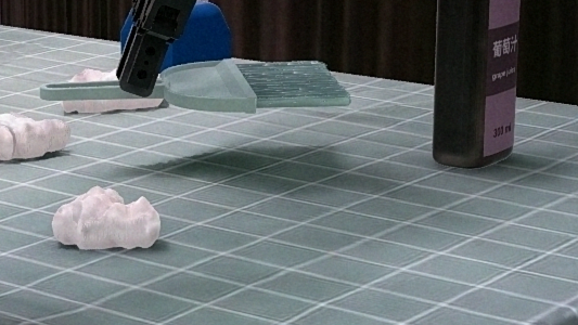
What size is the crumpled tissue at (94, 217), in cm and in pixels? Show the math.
Actual size ≈ 6.0 cm
Edges: (53, 219), (159, 216)
Size in the image = √((159 − 53)² + (219 − 216)²) = 106 px
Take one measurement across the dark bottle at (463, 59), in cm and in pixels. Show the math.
Actual size ≈ 5.8 cm
Edges: (434, 58), (517, 61)
Size in the image = √((517 − 434)² + (61 − 58)²) = 83 px
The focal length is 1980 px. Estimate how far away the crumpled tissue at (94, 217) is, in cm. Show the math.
Depth = focal length × actual size ÷ size in the image = 1980 × 6.0 ÷ 106 = 112.1 cm
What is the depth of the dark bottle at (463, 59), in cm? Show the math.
Depth = focal length × actual size ÷ size in the image = 1980 × 5.8 ÷ 83 = 138.4 cm
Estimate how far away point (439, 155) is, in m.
1.307
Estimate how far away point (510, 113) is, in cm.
131.7
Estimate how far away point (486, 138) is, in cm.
129.6
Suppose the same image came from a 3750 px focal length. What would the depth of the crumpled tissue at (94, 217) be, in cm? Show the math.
Depth = focal length × actual size ÷ size in the image = 3750 × 6.0 ÷ 106 = 212.3 cm
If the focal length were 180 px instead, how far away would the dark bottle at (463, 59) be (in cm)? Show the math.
Depth = focal length × actual size ÷ size in the image = 180 × 5.8 ÷ 83 = 12.6 cm
